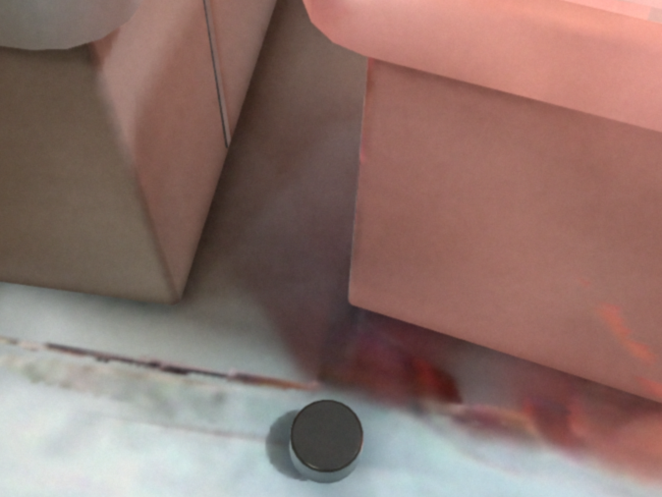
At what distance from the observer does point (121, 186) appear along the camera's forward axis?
0.467 feet

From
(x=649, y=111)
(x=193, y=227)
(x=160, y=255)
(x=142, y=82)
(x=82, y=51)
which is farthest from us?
(x=193, y=227)

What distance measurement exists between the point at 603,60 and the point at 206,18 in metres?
0.108

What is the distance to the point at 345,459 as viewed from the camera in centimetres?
16.1

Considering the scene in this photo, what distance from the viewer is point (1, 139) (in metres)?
0.134

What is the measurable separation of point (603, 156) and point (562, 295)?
0.047 m

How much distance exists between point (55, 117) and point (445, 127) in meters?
0.067

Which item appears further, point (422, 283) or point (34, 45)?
point (422, 283)

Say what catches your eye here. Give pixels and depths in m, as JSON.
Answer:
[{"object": "dark cap", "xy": [326, 437], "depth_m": 0.163}]

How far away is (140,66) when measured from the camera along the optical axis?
13.2 centimetres

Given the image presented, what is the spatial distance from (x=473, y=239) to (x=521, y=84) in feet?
0.185

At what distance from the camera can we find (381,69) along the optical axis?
113 mm

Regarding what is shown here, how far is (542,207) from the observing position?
0.425 feet

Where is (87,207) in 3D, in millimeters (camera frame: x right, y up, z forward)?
(-51, 9, 151)

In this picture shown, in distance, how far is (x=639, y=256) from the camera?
0.133m

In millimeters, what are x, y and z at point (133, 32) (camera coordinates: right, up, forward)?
(-34, 37, 126)

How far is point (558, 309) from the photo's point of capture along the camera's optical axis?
6.24 inches
